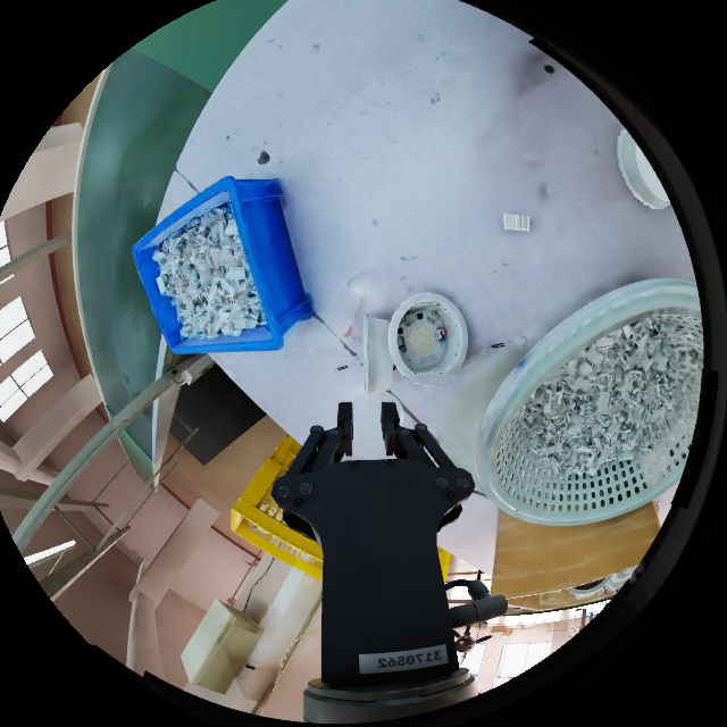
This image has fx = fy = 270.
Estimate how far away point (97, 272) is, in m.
0.51
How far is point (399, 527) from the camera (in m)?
0.09
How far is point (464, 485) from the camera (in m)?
0.10
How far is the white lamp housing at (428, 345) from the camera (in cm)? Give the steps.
True size ≈ 7.3 cm
Endpoints: (428, 292), (428, 385)
Apparent size = 385 - 292 = 93 px
Distance from the camera = focal length × true size / apparent size = 270 × 7.3 / 93 = 21.2 cm
